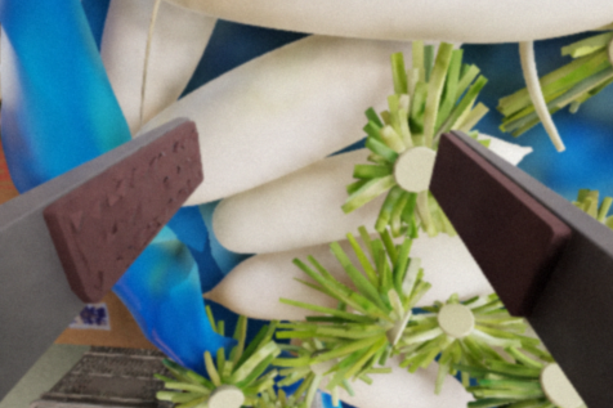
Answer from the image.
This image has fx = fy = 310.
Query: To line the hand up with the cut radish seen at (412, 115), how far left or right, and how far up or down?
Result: right: 39 mm, then up: 3 mm
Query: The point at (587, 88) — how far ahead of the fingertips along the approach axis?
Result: about 84 mm
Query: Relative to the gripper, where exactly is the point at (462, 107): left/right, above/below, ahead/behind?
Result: right: 61 mm, then up: 6 mm, then forward: 45 mm
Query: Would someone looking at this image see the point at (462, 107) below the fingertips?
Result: no
